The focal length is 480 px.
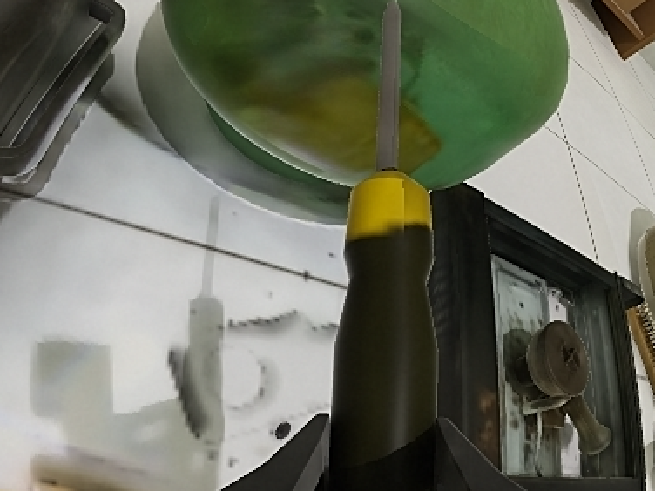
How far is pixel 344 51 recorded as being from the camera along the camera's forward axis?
0.22m

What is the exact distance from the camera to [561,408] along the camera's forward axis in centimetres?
40.6

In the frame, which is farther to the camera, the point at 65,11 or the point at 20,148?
the point at 65,11

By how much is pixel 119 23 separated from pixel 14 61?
0.10 meters

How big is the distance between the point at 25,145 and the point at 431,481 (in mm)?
263

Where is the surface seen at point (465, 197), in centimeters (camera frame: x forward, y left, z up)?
(38.5, -11.3, 4.1)

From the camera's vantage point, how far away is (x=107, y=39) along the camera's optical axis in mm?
289

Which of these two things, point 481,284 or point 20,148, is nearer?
point 20,148

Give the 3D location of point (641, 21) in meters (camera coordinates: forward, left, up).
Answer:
(1.371, -1.109, 0.866)

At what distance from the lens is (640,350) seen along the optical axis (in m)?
0.58

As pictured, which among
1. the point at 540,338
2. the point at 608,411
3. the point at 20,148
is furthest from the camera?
the point at 608,411

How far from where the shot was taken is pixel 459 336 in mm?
318

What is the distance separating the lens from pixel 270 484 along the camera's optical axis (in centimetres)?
6.8

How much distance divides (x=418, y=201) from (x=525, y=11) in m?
0.19

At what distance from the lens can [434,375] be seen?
107mm

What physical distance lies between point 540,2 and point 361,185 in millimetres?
224

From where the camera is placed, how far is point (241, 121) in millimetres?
278
